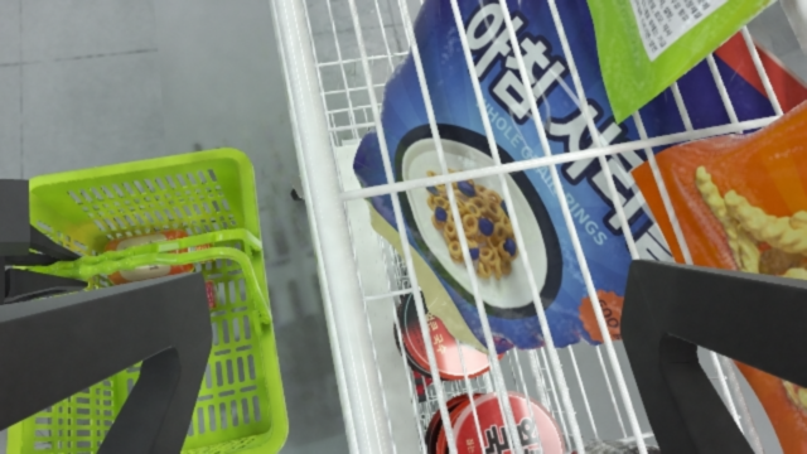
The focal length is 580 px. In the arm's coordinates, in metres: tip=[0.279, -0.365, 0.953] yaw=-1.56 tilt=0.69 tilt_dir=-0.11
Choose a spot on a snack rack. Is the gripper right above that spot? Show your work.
Snack rack: pixel (333, 237)
Where the gripper would land: (352, 392)
Offset right in the image ≈ -0.018 m
Offset up in the image ≈ 0.046 m
Image right, in the arm's axes = (cos(yaw), sin(yaw)) = (cos(-1.56), sin(-1.56)) = (0.011, -1.000)
Image up, in the arm's axes = (-sin(yaw), cos(yaw)) = (1.000, 0.011)
Move = offset right * image right + offset up * image up = -0.018 * (0.011, -1.000) + 0.046 * (1.000, 0.011) = (0.046, 0.019) m
New position = tip + move = (0.279, -0.365) + (0.046, 0.019) = (0.325, -0.346) m
Distance to move = sqrt(0.046^2 + 0.019^2) = 0.050 m
Lined up (within 0.02 m)? 0.050 >= 0.02, so no
